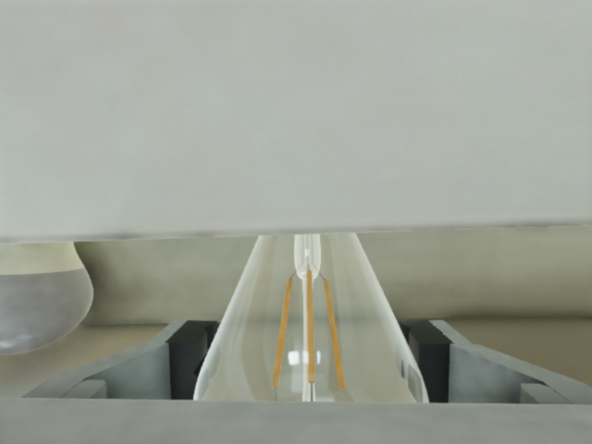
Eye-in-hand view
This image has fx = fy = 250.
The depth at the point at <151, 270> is seven inches.
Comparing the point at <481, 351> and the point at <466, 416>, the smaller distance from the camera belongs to the point at <466, 416>.
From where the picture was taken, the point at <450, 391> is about three inches away.
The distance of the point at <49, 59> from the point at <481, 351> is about five inches.
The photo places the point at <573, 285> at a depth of seven inches.
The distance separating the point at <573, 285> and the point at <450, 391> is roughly seven inches.
